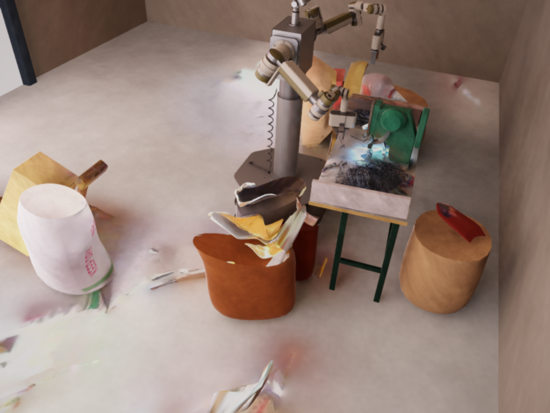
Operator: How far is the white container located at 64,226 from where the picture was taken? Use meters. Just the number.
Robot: 2.44
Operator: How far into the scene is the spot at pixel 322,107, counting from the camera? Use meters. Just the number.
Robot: 2.27
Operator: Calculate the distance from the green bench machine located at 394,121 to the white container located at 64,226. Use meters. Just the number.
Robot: 1.78
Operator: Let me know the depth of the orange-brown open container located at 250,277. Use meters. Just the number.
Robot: 2.44
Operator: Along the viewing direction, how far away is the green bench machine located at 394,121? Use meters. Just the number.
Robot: 2.50
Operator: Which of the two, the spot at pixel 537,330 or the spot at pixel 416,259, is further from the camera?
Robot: spot at pixel 416,259
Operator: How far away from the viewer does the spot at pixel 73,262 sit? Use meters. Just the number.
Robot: 2.59
